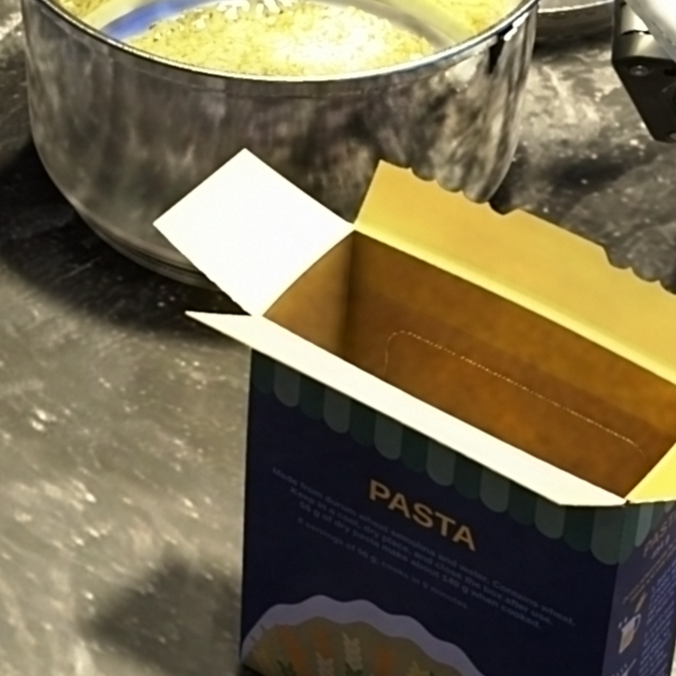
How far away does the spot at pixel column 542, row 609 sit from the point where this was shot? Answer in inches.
32.2 inches
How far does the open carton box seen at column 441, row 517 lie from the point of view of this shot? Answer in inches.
32.3 inches
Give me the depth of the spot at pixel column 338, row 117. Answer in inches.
37.8 inches
